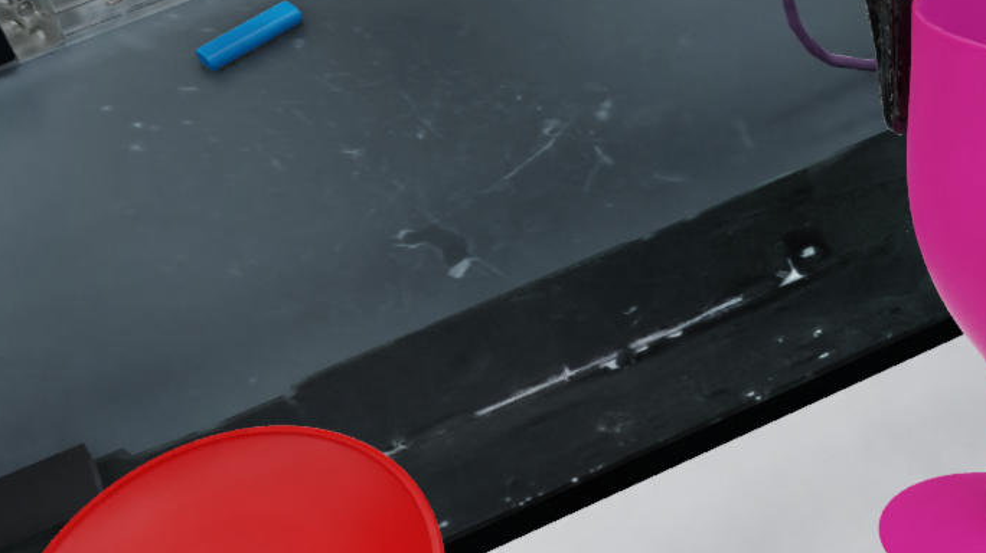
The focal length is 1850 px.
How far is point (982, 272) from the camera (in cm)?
49.3
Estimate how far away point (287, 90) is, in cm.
102.5
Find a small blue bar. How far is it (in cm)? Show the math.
Location: (281, 20)
Edges: (201, 62), (298, 8)
Apparent size = sqrt((298 - 201)^2 + (62 - 8)^2) = 111 px
Physical size ≈ 6.4 cm
Distance from the camera = focal length * physical size / apparent size = 1850 * 6.4 / 111 = 106.7 cm
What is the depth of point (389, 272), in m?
0.90
